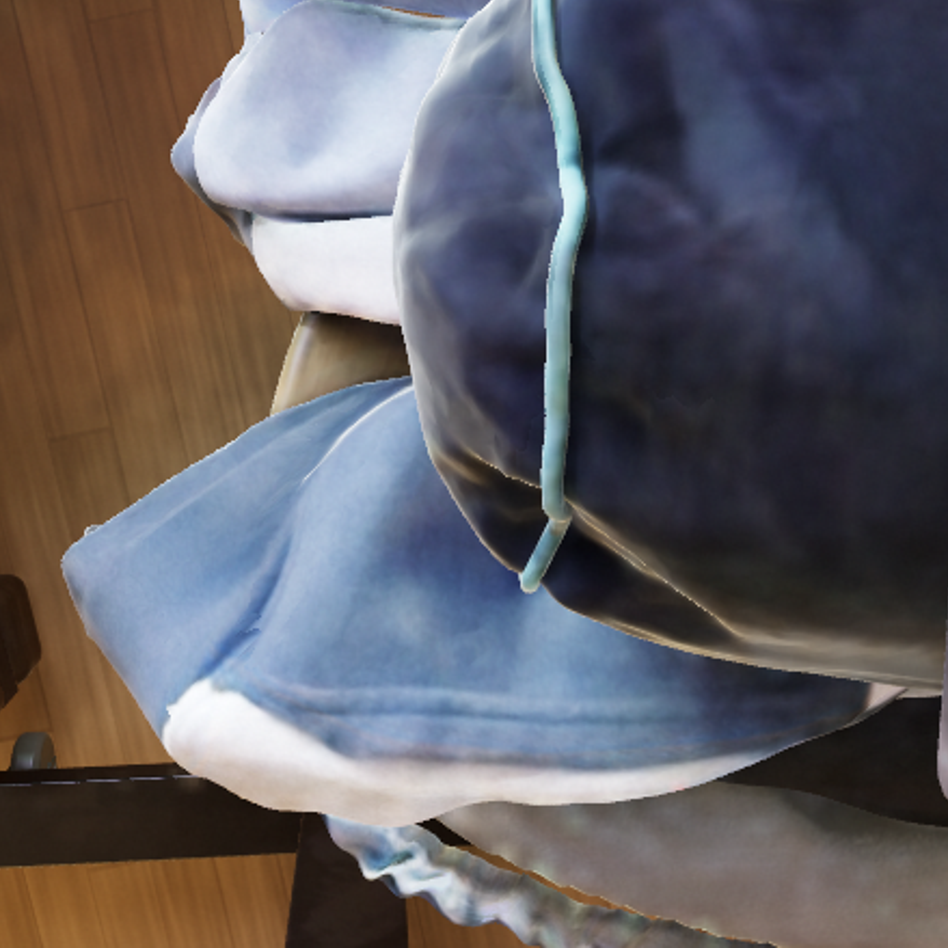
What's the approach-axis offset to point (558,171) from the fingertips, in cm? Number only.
10.9

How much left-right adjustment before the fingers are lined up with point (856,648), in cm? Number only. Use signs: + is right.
8.3

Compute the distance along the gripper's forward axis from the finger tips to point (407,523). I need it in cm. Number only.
24.3

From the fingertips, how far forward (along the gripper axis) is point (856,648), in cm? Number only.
11.4

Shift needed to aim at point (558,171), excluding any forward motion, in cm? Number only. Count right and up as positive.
2.4, 4.3

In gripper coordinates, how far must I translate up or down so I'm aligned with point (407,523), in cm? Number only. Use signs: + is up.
-5.6

